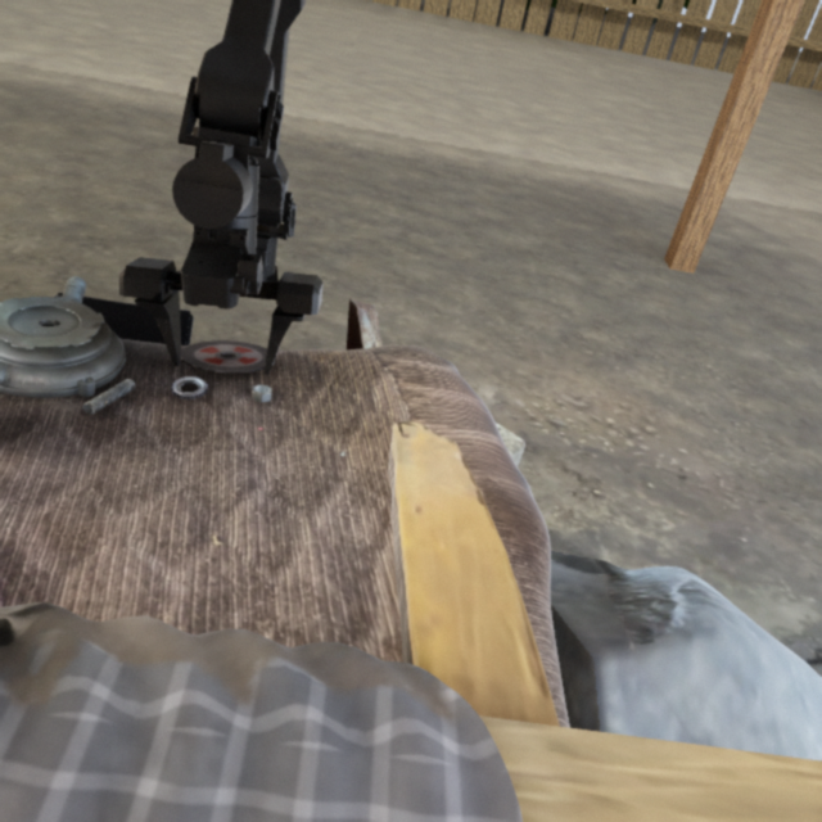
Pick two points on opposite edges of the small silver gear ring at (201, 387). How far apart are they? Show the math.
True span ≈ 3.5 cm
Edges: (171, 387), (207, 387)
Apparent span = 207 − 171 = 36 px
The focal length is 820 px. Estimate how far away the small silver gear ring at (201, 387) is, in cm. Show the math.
Depth = focal length × true span / apparent span = 820 × 3.5 / 36 = 79.7 cm
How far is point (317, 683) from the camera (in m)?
0.369
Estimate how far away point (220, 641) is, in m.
0.389
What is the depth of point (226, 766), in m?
0.325
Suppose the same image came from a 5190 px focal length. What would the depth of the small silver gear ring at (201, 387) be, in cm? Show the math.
Depth = focal length × true span / apparent span = 5190 × 3.5 / 36 = 504.6 cm
